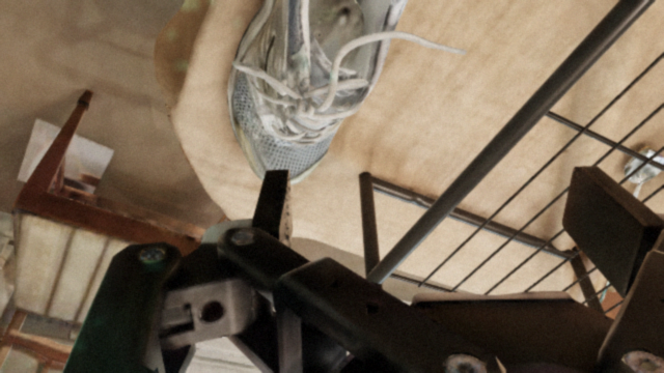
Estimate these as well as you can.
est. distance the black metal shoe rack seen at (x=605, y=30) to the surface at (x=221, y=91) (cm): 31
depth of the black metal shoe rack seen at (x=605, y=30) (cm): 28
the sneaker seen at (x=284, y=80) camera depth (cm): 34
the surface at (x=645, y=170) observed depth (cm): 55
